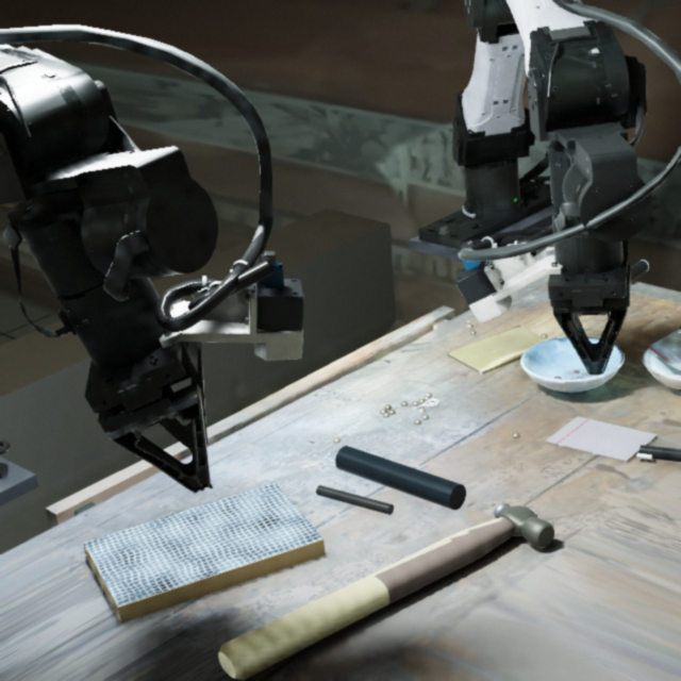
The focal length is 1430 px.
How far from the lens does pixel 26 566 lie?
1.114m

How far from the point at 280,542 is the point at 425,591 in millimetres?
121

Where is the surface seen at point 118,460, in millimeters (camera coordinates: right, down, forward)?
(-372, 201, 2404)

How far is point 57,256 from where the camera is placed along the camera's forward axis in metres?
0.870

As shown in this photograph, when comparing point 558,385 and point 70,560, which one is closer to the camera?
point 70,560

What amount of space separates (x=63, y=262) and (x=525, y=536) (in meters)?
0.405

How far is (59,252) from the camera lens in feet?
2.850

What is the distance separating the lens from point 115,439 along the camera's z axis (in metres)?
0.905

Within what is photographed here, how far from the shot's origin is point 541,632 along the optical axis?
964mm

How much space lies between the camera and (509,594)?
1008 mm

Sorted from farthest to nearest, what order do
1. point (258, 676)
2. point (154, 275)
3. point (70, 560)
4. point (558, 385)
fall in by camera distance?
point (558, 385)
point (70, 560)
point (258, 676)
point (154, 275)

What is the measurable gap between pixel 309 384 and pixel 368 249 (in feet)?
4.189

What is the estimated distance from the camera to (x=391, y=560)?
3.492 ft

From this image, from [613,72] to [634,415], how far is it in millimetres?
292

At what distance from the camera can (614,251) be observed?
1.197m

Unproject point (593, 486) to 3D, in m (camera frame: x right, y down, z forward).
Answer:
(0.198, 0.115, 1.127)

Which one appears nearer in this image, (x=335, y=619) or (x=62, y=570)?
(x=335, y=619)
